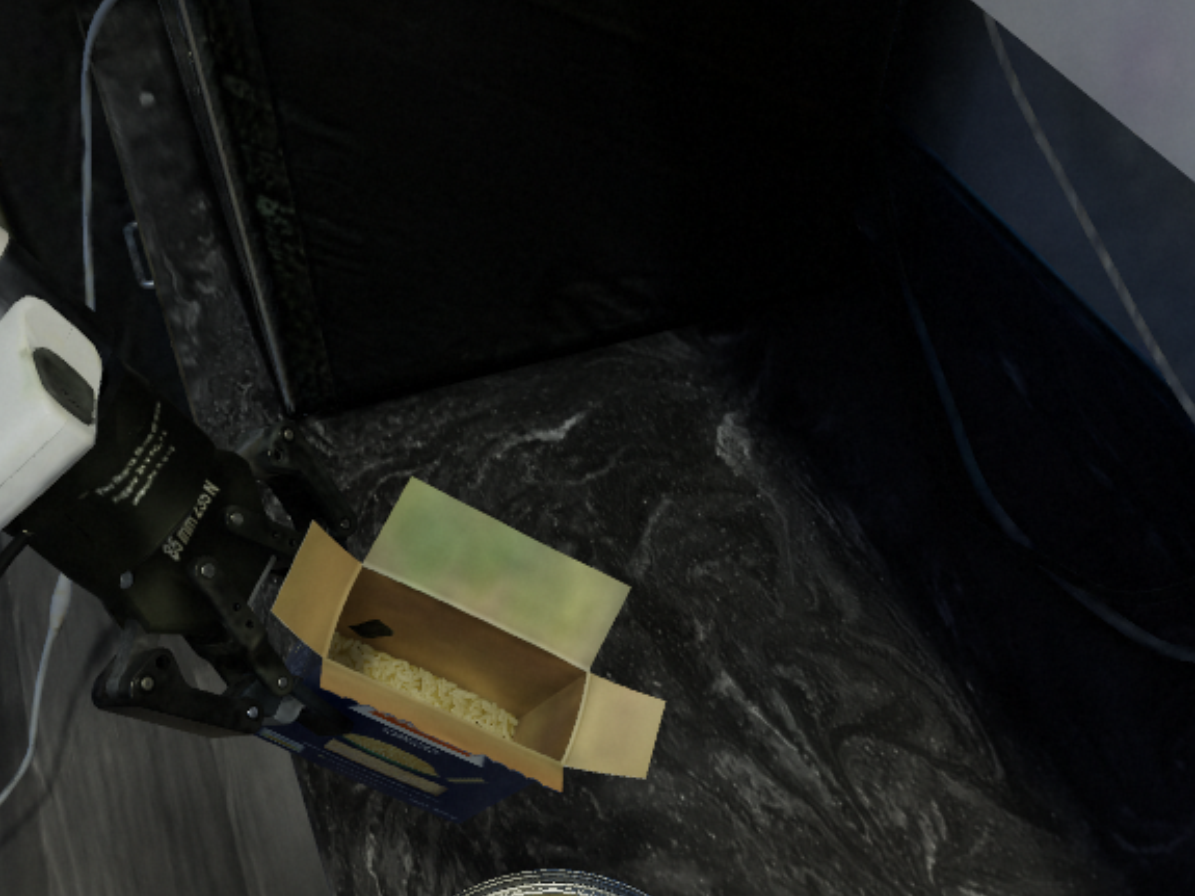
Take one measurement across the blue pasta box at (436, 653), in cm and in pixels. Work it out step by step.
Physical span ≈ 16.9 cm
Edges: (282, 582), (652, 753)
Span in the image = √((652 − 282)² + (753 − 582)²) = 408 px
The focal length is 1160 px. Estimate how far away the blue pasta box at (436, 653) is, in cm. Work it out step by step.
Distance = focal length × physical span / span in the image = 1160 × 16.9 / 408 = 48.0 cm
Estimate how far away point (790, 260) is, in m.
0.936
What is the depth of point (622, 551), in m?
0.803
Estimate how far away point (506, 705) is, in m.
0.565
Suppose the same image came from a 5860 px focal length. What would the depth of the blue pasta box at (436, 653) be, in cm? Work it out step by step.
Distance = focal length × physical span / span in the image = 5860 × 16.9 / 408 = 242.7 cm
